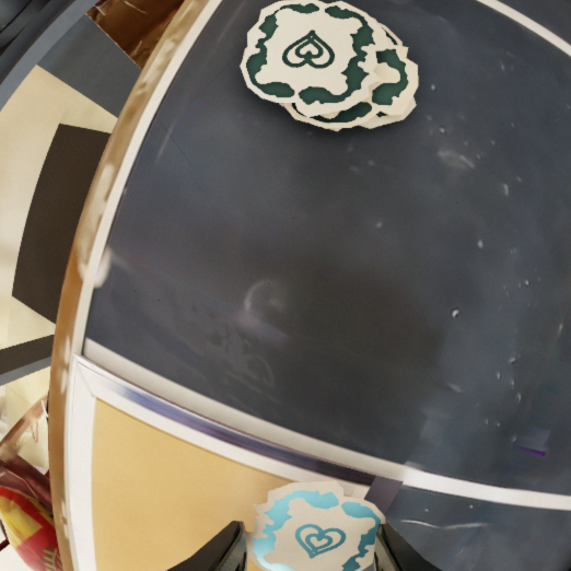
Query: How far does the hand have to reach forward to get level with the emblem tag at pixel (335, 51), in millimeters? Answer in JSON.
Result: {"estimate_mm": 19}
